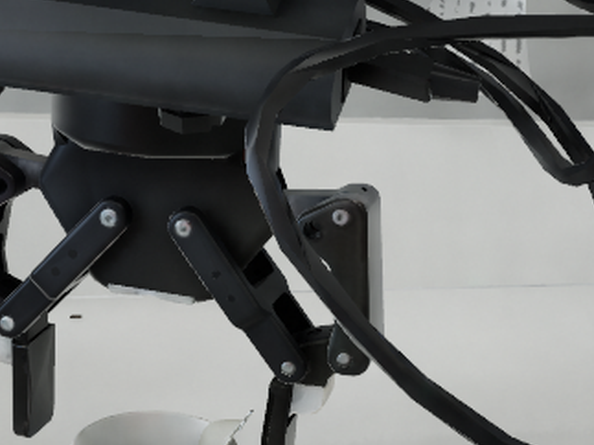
Q1. I want to know how far the spot at pixel 214,140 is from the camera. In millimetres, please. Number only.
A1. 374

Q2. Work out how far the spot at pixel 526,219 is from the spot at pixel 96,195. In millimetres, please. Number only.
A2. 442

Q3. Which has the larger depth value, the spot at pixel 148,376 or the spot at pixel 361,43?
A3. spot at pixel 148,376

Q4. Is the spot at pixel 171,260 at less than 900mm from the camera? Reply YES or NO.
A4. YES.

Q5. Depth ordering question: the spot at pixel 526,219 in front of the spot at pixel 212,173 relative to the camera? Reply YES or NO.
A5. NO.

Q6. Quick one: depth of the spot at pixel 96,195 in millimetres? Number only.
A6. 407

Q7. So how far is the spot at pixel 361,43 from the spot at pixel 214,140 in millimetres? Number only.
A7. 117

